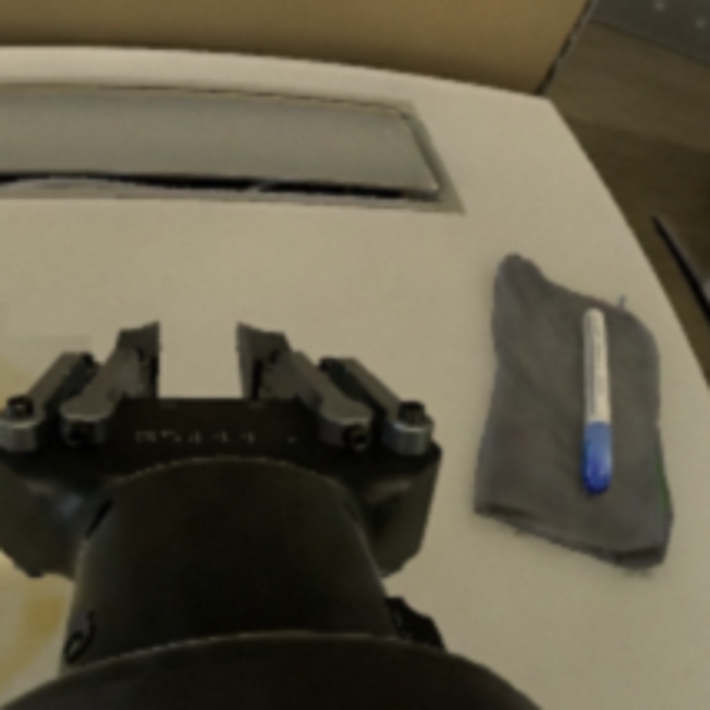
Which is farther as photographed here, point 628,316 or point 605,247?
point 605,247

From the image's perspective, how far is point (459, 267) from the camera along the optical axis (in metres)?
0.467

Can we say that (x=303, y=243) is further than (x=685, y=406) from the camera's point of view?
No

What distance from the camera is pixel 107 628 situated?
0.066m

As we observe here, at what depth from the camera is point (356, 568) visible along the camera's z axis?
0.083 meters

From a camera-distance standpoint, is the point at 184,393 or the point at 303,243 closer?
the point at 184,393

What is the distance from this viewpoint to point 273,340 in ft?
0.647

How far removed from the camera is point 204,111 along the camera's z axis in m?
0.468

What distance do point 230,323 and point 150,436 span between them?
0.254m

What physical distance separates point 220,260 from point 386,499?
0.994 ft

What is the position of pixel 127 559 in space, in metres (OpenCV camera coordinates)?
(-0.028, 0.026, 0.077)

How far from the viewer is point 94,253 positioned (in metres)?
0.367

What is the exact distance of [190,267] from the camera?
386 millimetres

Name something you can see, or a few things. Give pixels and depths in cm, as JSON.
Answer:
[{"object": "grey cleaning cloth", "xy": [532, 356], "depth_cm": 43.4}, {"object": "cable hatch lid", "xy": [141, 144], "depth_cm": 42.5}]

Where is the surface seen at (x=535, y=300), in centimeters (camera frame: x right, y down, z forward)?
(13.3, -3.8, 46.5)

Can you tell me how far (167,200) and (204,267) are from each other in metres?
0.060

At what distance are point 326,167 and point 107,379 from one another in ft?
1.214

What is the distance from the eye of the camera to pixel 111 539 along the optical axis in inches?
3.29
